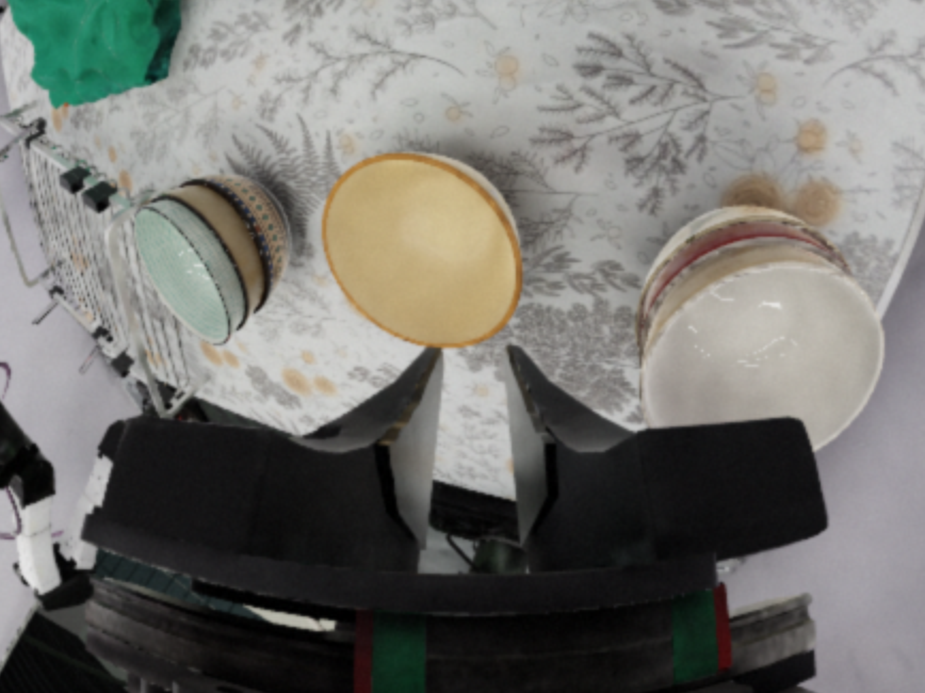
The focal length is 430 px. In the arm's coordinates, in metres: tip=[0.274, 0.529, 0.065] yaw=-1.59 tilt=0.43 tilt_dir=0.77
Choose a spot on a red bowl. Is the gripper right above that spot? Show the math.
Red bowl: pixel (774, 231)
Spot straight below the gripper: (544, 205)
Gap right in the picture ≈ 0.106 m
Gap up in the picture ≈ 0.036 m (as if seen from straight overhead; perspective puts the point's pixel below the landing spot)
Picture right, in the arm's axes = (cos(yaw), sin(yaw)) = (cos(-1.59), sin(-1.59)) = (-0.019, -1.000)
Picture up, in the arm's axes = (-sin(yaw), cos(yaw)) = (1.000, -0.019)
Move = gap right × picture right + gap up × picture up = 0.106 × (-0.019, -1.000) + 0.036 × (1.000, -0.019) = (0.034, -0.107) m
Target = tip + move = (0.274, 0.529) + (0.034, -0.107) = (0.308, 0.422) m
Length of the move = √(0.034² + (-0.107)²) = 0.112 m
Lined up (within 0.02 m)? 0.112 ≥ 0.02, so no
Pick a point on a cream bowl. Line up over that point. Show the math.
Cream bowl: pixel (461, 246)
Spot straight below the gripper: (544, 205)
Gap right in the picture ≈ -0.049 m
Gap up in the picture ≈ -0.030 m
Picture right, in the arm's axes = (cos(yaw), sin(yaw)) = (cos(-1.59), sin(-1.59)) = (-0.019, -1.000)
Picture up, in the arm's axes = (-sin(yaw), cos(yaw)) = (1.000, -0.019)
Move = gap right × picture right + gap up × picture up = -0.049 × (-0.019, -1.000) + (-0.030) × (1.000, -0.019) = (-0.029, 0.050) m
Target = tip + move = (0.274, 0.529) + (-0.029, 0.050) = (0.245, 0.579) m
Length of the move = √((-0.029)² + 0.050²) = 0.058 m
Lined up before moving (within 0.02 m)? 0.058 ≥ 0.02, so no
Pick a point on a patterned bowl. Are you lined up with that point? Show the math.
Patterned bowl: pixel (258, 203)
Spot straight below the gripper: (544, 205)
Gap right in the picture ≈ -0.181 m
Gap up in the picture ≈ 0.006 m
Picture right, in the arm's axes = (cos(yaw), sin(yaw)) = (cos(-1.59), sin(-1.59)) = (-0.019, -1.000)
Picture up, in the arm's axes = (-sin(yaw), cos(yaw)) = (1.000, -0.019)
Move = gap right × picture right + gap up × picture up = -0.181 × (-0.019, -1.000) + 0.006 × (1.000, -0.019) = (0.009, 0.181) m
Target = tip + move = (0.274, 0.529) + (0.009, 0.181) = (0.283, 0.710) m
Length of the move = √(0.009² + 0.181²) = 0.181 m
Lined up (within 0.02 m)? 0.181 ≥ 0.02, so no
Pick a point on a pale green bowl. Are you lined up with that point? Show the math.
Pale green bowl: pixel (186, 284)
Spot straight below the gripper: (544, 205)
Gap right in the picture ≈ -0.263 m
Gap up in the picture ≈ -0.052 m
Picture right, in the arm's axes = (cos(yaw), sin(yaw)) = (cos(-1.59), sin(-1.59)) = (-0.019, -1.000)
Picture up, in the arm's axes = (-sin(yaw), cos(yaw)) = (1.000, -0.019)
Move = gap right × picture right + gap up × picture up = -0.263 × (-0.019, -1.000) + (-0.052) × (1.000, -0.019) = (-0.047, 0.264) m
Target = tip + move = (0.274, 0.529) + (-0.047, 0.264) = (0.227, 0.793) m
Length of the move = √((-0.047)² + 0.264²) = 0.268 m
Lined up (within 0.02 m)? 0.268 ≥ 0.02, so no
